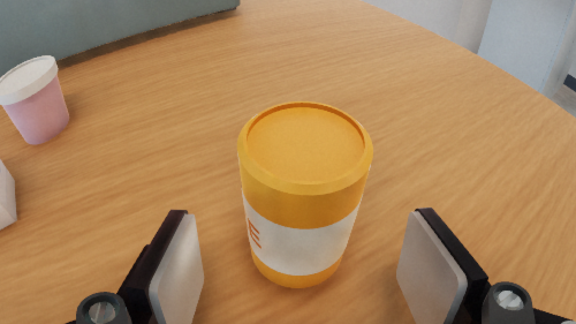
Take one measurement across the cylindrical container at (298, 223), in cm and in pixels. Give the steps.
Actual size ~ 3.8 cm
Opposite edges: (242, 194), (362, 194)
Apparent size = 362 - 242 = 120 px
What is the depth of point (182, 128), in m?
0.21
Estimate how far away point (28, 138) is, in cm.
18.6
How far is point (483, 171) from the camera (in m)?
0.17
